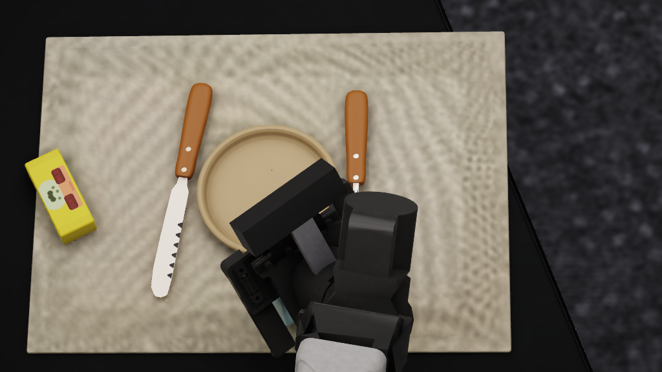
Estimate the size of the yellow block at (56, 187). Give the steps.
True size: about 8.2 cm
Edges: (41, 156), (81, 236)
Apparent size = sqrt((81 - 41)^2 + (236 - 156)^2) = 89 px
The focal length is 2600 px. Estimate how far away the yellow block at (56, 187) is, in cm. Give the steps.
Depth = focal length * true size / apparent size = 2600 * 8.2 / 89 = 239.6 cm
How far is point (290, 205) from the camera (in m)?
2.024
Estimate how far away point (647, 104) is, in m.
3.114
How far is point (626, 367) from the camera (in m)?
2.980
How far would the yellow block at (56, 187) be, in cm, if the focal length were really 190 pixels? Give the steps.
Depth = focal length * true size / apparent size = 190 * 8.2 / 89 = 17.5 cm
